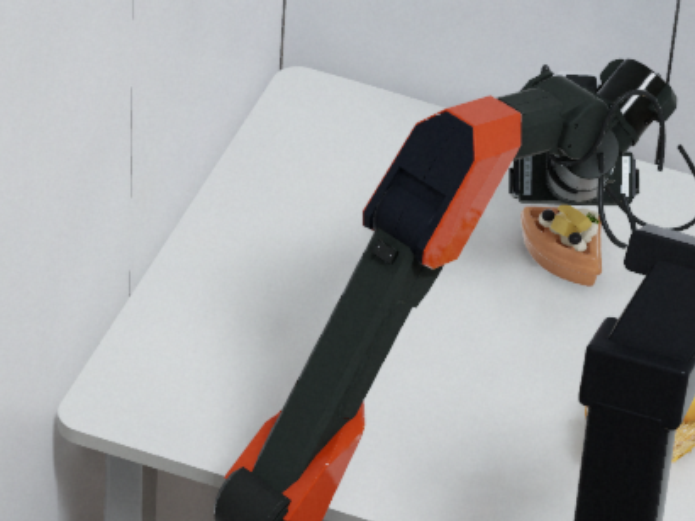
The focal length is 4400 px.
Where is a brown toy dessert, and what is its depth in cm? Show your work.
Pixel: (578, 231)
Edge pixels: (525, 246), (601, 246)
Size in pixels = 601 − 525 = 76 px
Actual size ≈ 7.5 cm
Distance from the camera = focal length × actual size / size in pixels = 4400 × 7.5 / 76 = 434.2 cm
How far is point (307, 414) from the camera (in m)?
3.961
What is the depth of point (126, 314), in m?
4.245
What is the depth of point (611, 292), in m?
4.289
